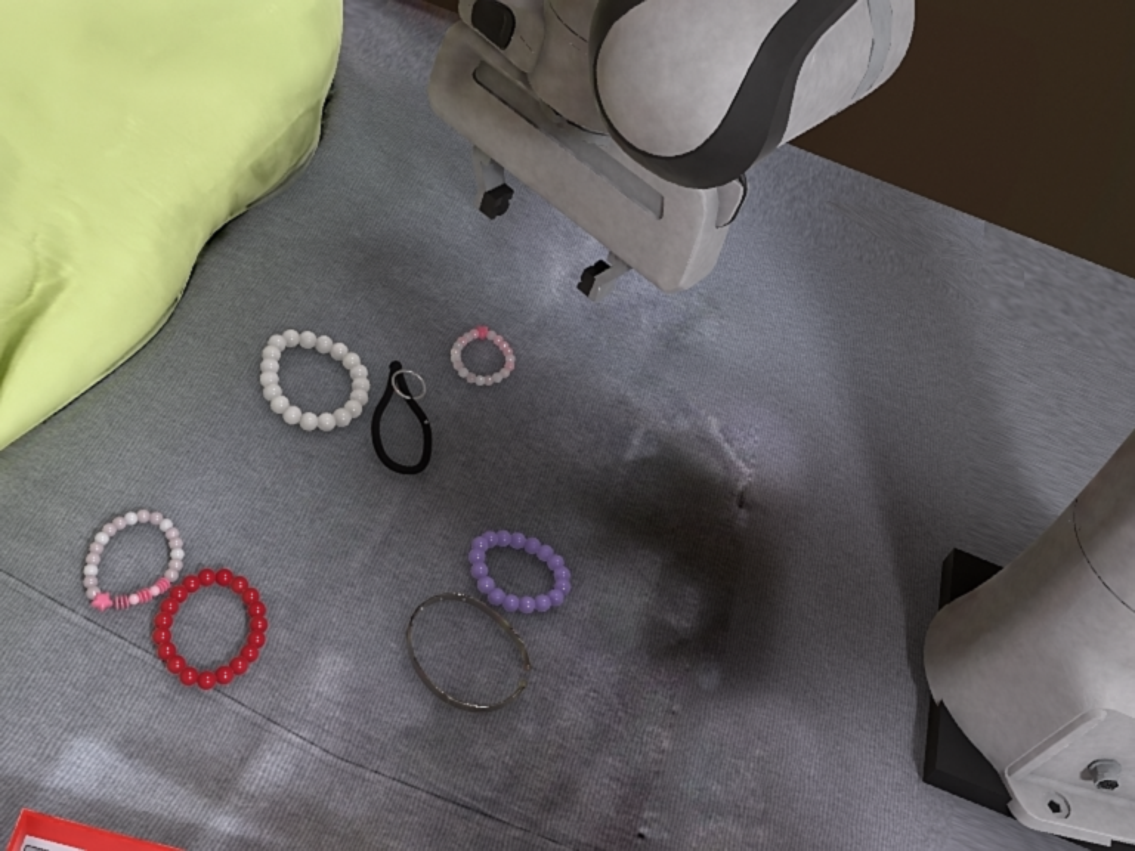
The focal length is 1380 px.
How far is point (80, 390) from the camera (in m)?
0.795
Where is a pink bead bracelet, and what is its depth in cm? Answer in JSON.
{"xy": [481, 380], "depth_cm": 88.4}
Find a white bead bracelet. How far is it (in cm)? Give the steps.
Location: (336, 418)
Opposite edges: (260, 376), (369, 386)
Size in the image = sqrt((369 - 260)^2 + (386 - 376)^2) = 109 px
Physical size ≈ 6.6 cm
Depth = focal length * physical size / size in the image = 1380 * 6.6 / 109 = 83.6 cm
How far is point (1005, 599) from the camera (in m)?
0.773
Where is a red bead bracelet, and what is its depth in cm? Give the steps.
Location: (179, 594)
Opposite edges: (168, 669), (250, 588)
Size in the image = sqrt((250 - 168)^2 + (669 - 588)^2) = 115 px
Physical size ≈ 6.2 cm
Depth = focal length * physical size / size in the image = 1380 * 6.2 / 115 = 74.4 cm
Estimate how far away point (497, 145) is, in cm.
80.5
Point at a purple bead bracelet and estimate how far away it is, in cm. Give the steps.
Location: (476, 569)
Opposite edges: (471, 571), (568, 571)
Size in the image = 568 - 471 = 97 px
Physical size ≈ 5.7 cm
Depth = focal length * physical size / size in the image = 1380 * 5.7 / 97 = 81.1 cm
